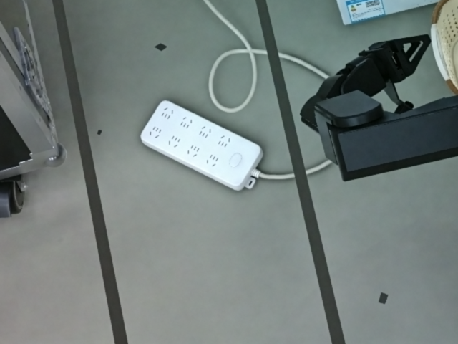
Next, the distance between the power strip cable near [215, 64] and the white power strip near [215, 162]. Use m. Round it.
0.2
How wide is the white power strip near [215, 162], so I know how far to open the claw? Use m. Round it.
0.1
